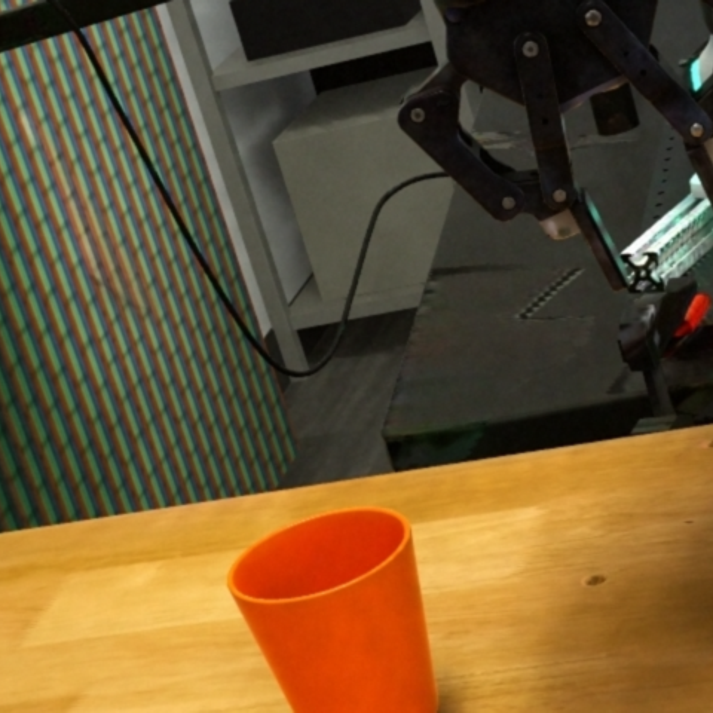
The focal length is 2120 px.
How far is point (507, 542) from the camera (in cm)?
101.2
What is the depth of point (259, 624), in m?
0.842
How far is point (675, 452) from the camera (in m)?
1.051
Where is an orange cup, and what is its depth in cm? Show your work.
Position in the image: (334, 635)
Opposite edges: (252, 632), (423, 605)
Size in the image = √((423 − 252)² + (632 − 605)²) = 173 px
Physical size ≈ 7.0 cm
Depth = focal length × physical size ÷ size in the image = 2120 × 7.0 ÷ 173 = 85.8 cm
